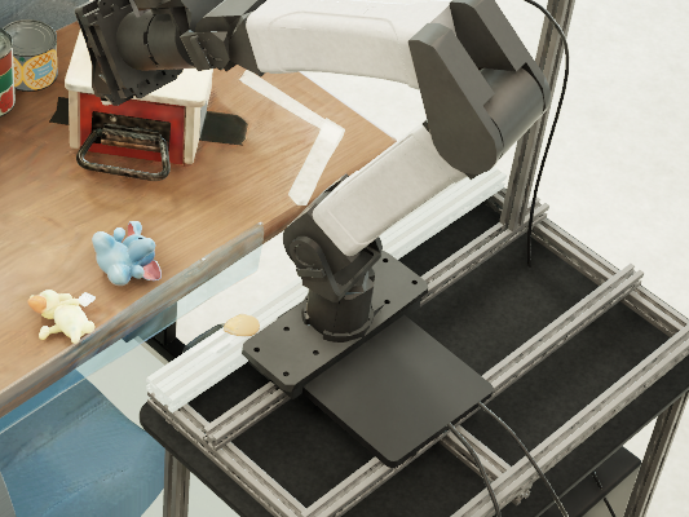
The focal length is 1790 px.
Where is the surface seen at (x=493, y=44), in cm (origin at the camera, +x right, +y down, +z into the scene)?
(12.0, -17.3, 145.2)

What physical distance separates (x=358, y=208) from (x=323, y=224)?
44 millimetres

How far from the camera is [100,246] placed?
5.845ft

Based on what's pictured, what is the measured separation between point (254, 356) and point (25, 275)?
26.6cm

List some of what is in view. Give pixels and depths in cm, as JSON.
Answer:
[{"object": "blue toy", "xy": [113, 255], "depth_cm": 178.7}, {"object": "yellow plush duck toy", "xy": [75, 325], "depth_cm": 173.1}]

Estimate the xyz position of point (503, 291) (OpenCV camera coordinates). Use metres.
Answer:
(0.167, 0.035, 1.883)

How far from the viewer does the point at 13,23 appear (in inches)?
78.43

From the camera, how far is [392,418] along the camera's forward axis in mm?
1689

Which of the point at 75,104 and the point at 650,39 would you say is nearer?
the point at 75,104

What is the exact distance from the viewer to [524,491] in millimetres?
1686

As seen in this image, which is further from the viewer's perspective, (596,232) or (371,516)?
(596,232)

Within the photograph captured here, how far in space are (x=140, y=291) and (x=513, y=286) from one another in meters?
0.395

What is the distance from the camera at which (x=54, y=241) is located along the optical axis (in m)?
1.837

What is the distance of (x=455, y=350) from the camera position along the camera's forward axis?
5.968 ft

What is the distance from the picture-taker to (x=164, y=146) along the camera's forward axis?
189.3cm

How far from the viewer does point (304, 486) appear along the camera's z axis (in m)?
1.683

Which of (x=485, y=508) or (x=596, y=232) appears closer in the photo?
(x=485, y=508)

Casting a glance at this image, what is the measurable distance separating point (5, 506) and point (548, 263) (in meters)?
0.630
